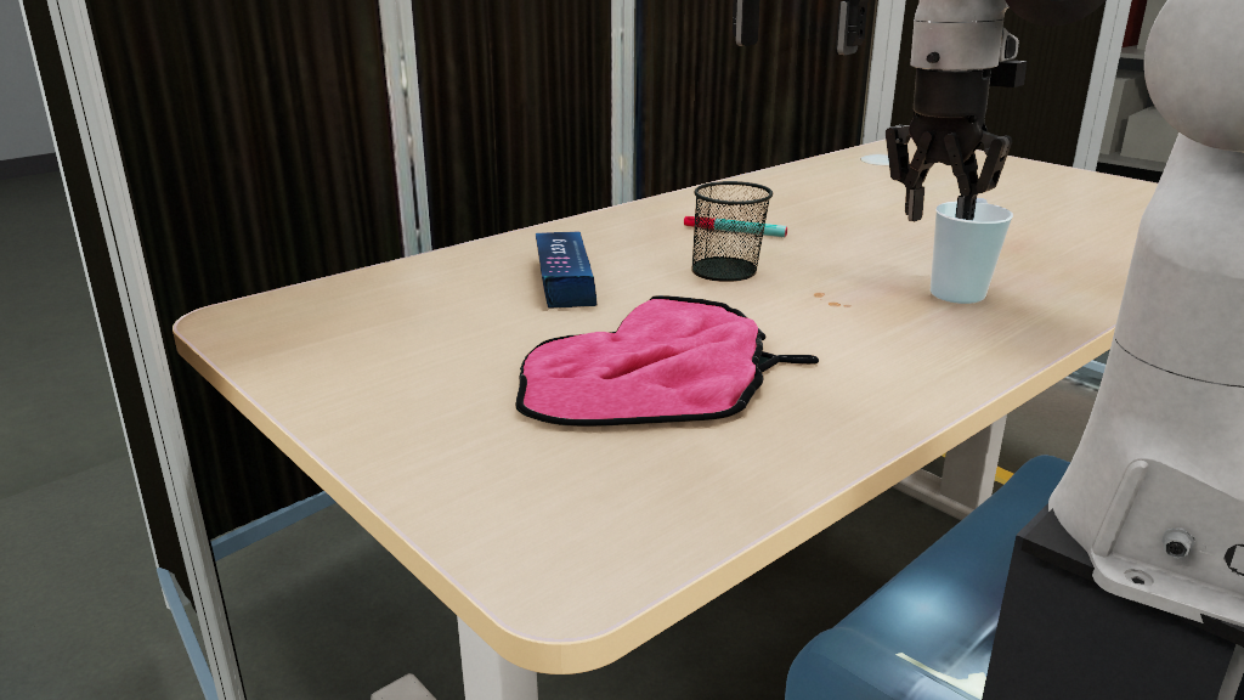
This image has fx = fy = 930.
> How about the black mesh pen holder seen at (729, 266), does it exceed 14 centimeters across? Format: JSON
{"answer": false}
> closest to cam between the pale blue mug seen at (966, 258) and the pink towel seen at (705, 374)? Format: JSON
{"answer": "pink towel"}
